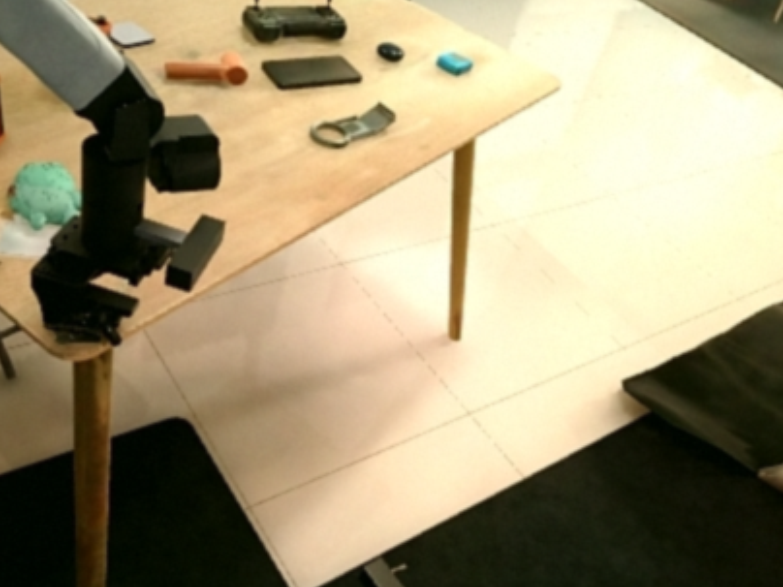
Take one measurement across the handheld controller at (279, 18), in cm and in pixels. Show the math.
Actual size ≈ 19.7 cm
Edges: (240, 18), (343, 18)
Size in the image = 343 - 240 = 103 px
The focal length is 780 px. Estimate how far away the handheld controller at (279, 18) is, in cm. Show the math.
Depth = focal length * actual size / size in the image = 780 * 19.7 / 103 = 149.2 cm
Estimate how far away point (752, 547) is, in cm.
181.6
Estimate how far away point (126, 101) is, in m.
0.634
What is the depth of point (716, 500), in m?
1.895
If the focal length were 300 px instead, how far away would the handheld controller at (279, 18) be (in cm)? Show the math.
Depth = focal length * actual size / size in the image = 300 * 19.7 / 103 = 57.4 cm
